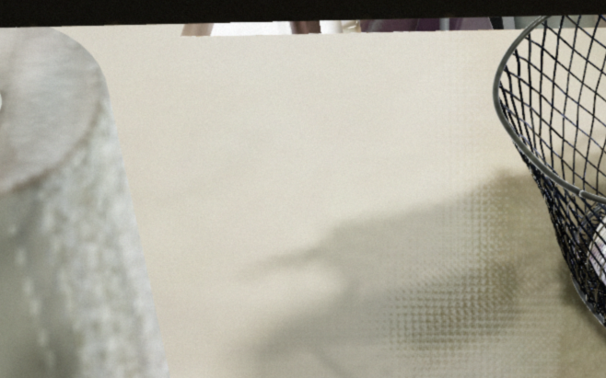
What's nearer the camera in this picture, the spot at pixel (x=245, y=36) or the black wire basket seen at (x=522, y=147)? The black wire basket seen at (x=522, y=147)
What's nearer the camera in this picture, the spot at pixel (x=122, y=120) or the spot at pixel (x=354, y=31)? The spot at pixel (x=122, y=120)
Estimate how far from the lens the spot at pixel (x=176, y=280) is. A rough figure will do. About 2.0 m
Distance of the spot at pixel (x=263, y=75) from the lens? A rough figure will do. About 2.1 m
distance camera the spot at pixel (x=352, y=337)
A rough figure will do. About 1.9 m
Kindly provide the distance between the spot at pixel (x=263, y=75) and the black wire basket seen at (x=522, y=147). A rough figure will do. About 0.3 m
How far does the camera sit from the spot at pixel (x=181, y=236)? A rough figure will do. About 2.0 m
